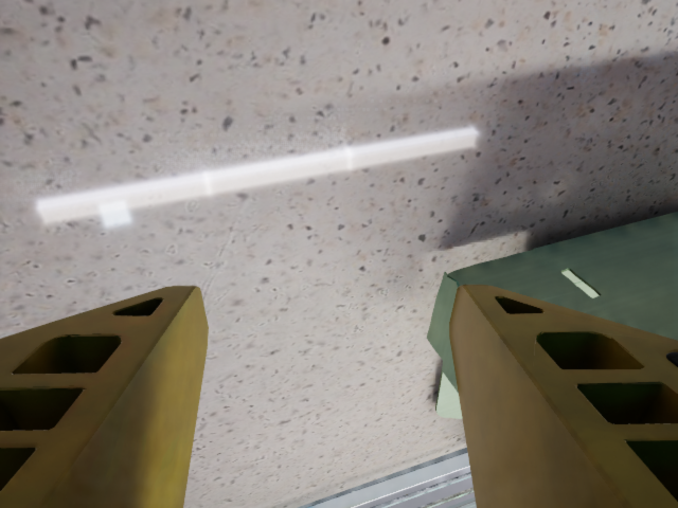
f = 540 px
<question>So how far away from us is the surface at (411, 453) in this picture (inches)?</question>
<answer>Approx. 13.6 inches.</answer>
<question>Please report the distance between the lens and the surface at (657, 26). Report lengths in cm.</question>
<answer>Approx. 19.4 centimeters.</answer>
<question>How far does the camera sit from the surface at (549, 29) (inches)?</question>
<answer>Approx. 7.1 inches.</answer>
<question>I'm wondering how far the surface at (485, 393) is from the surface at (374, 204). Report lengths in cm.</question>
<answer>Approx. 12.7 centimeters.</answer>
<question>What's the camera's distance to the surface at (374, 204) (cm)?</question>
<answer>Approx. 20.2 centimeters.</answer>
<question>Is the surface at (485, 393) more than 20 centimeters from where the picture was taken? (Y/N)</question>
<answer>N.</answer>
